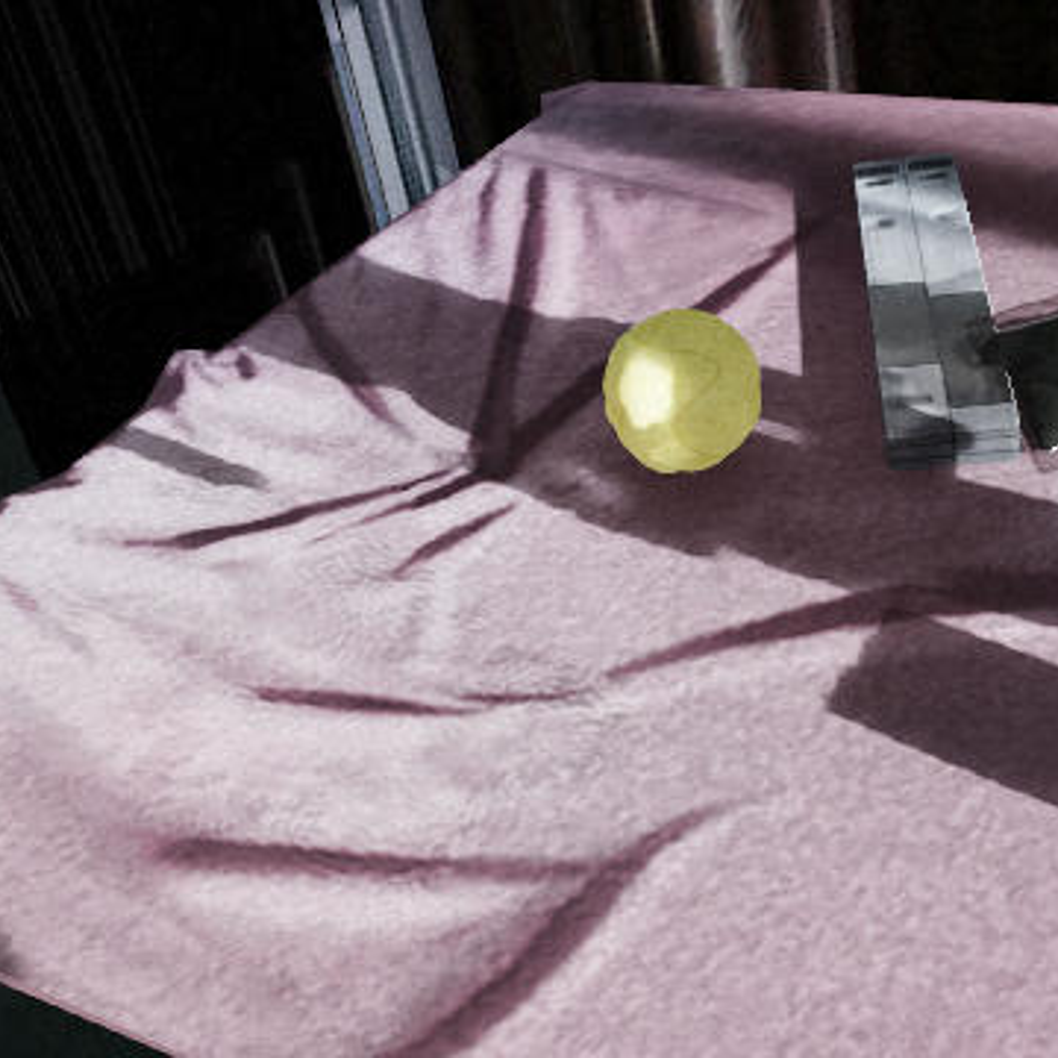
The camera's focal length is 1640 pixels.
Input: How wide does the yellow ball at pixel (650, 386) measure?
Output: About 6.6 cm.
Input: Depth to the long grey bar at pixel (971, 412), please.
Output: About 69.1 cm.
